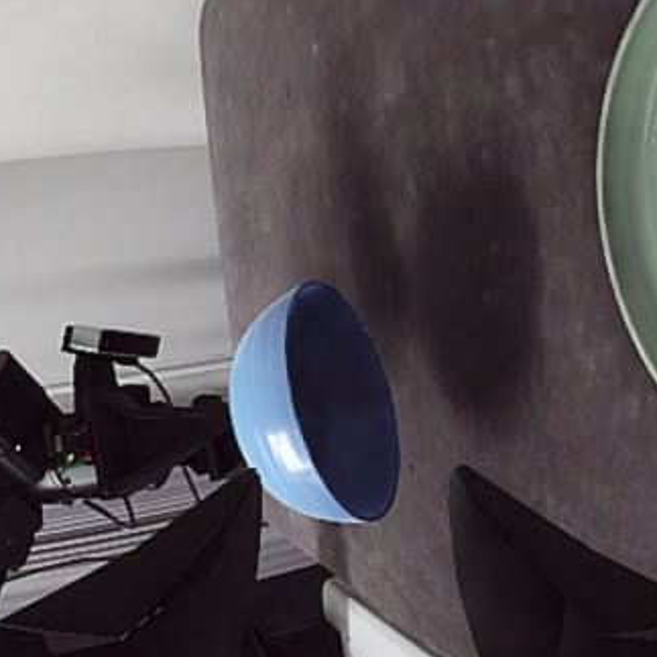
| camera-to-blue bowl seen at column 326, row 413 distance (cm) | 39.7 |
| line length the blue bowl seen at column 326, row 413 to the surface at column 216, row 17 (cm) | 62.4 |
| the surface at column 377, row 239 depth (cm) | 45.4 |
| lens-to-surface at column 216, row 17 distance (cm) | 76.8 |
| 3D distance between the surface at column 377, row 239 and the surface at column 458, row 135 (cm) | 12.3 |
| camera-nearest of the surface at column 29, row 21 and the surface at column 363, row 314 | surface at column 363, row 314 |
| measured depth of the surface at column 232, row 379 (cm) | 31.0 |
